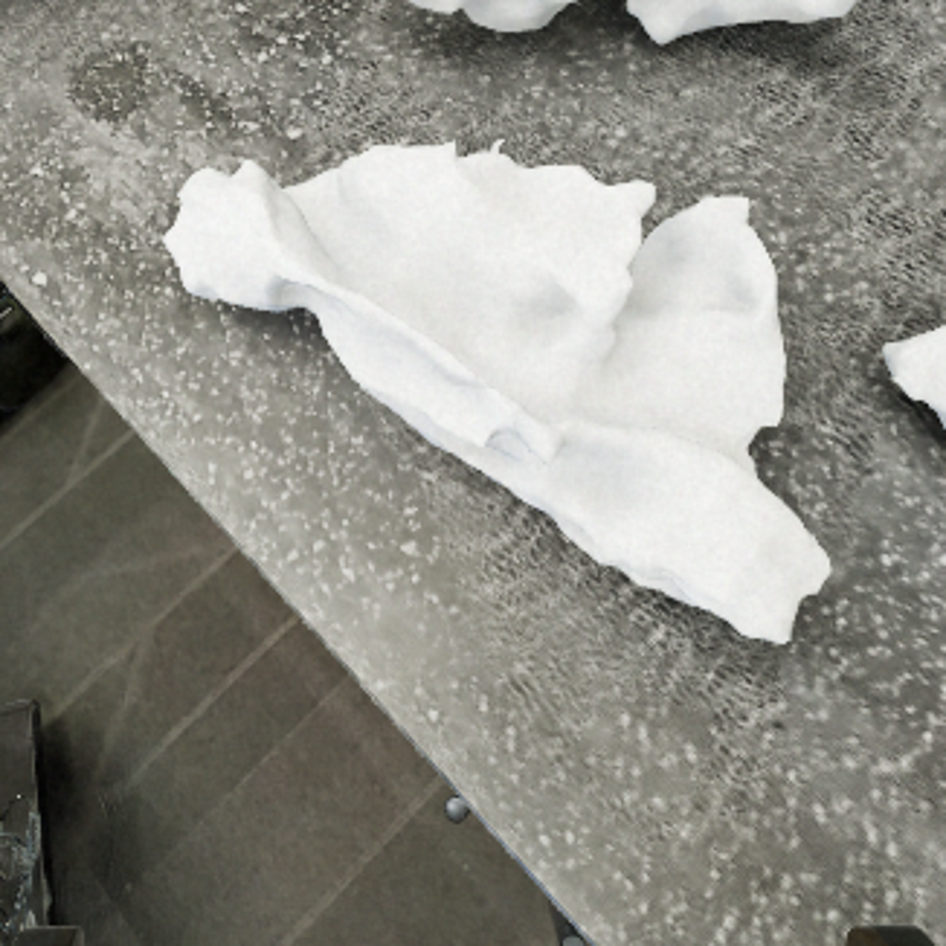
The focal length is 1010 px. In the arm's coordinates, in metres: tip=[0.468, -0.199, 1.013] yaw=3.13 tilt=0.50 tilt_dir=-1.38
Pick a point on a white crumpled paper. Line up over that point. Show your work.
White crumpled paper: pixel (477, 300)
Going straight down, the gripper lands at: (488, 793)
Error right in the picture ≈ 0.005 m
Error up in the picture ≈ 0.131 m
Picture right, in the arm's axes = (cos(yaw), sin(yaw)) = (cos(3.13), sin(3.13)) = (-1.000, 0.012)
Picture up, in the arm's axes = (-sin(yaw), cos(yaw)) = (-0.012, -1.000)
Move = error right * picture right + error up * picture up = 0.005 * (-1.000, 0.012) + 0.131 * (-0.012, -1.000) = (-0.007, -0.131) m
New position = tip + move = (0.468, -0.199) + (-0.007, -0.131) = (0.461, -0.330) m
Distance to move = sqrt((-0.007)^2 + (-0.131)^2) = 0.131 m
Already lined up (within 0.02 m)? 0.131 >= 0.02, so no
